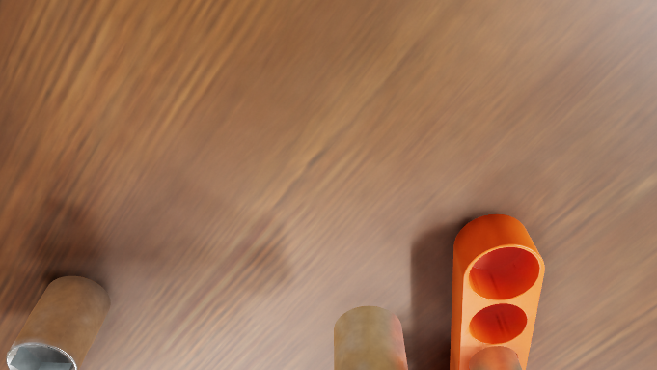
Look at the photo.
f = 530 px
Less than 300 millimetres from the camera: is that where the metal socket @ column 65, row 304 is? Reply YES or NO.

YES

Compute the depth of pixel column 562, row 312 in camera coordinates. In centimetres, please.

approximately 14.5 centimetres

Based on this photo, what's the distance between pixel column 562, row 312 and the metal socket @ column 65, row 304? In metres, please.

approximately 0.127 metres

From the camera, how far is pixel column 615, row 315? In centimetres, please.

approximately 14.6 centimetres

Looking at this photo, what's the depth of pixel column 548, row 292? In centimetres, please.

approximately 14.0 centimetres

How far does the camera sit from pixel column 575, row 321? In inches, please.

approximately 5.8 inches

